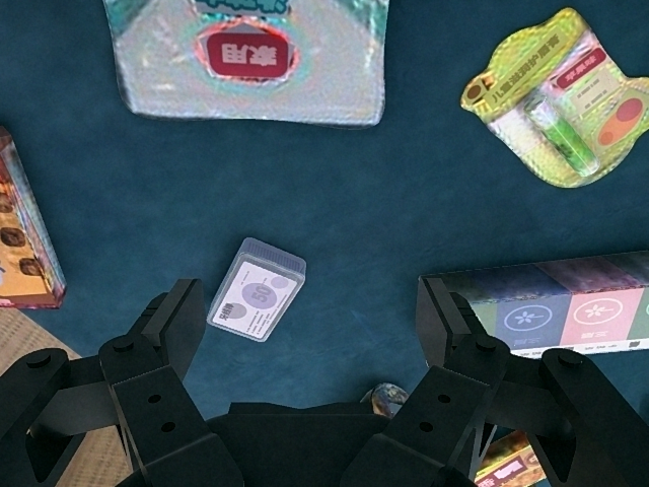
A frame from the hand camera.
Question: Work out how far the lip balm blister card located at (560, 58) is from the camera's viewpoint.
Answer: 28.0 cm

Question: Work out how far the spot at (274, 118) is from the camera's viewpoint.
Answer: 29.9 cm

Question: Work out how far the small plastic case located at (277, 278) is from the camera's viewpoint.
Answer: 36.2 cm

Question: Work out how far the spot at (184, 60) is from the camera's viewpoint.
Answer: 27.4 cm

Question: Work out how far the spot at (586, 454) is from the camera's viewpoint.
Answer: 8.8 cm

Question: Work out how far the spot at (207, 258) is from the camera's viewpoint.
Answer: 38.1 cm

